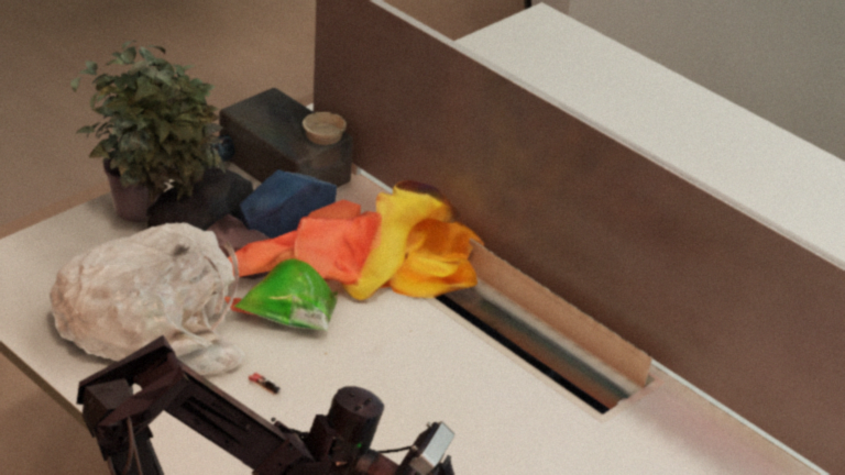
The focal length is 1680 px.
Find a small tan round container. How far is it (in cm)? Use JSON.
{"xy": [332, 131], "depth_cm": 277.9}
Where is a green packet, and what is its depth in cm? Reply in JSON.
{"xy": [313, 297], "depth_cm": 249.2}
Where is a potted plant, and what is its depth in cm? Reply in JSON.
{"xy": [144, 131], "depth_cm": 252.0}
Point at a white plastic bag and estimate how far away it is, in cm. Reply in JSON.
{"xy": [176, 262], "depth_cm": 242.3}
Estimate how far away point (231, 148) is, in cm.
282.6
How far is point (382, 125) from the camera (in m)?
2.75
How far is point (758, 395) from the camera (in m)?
2.35
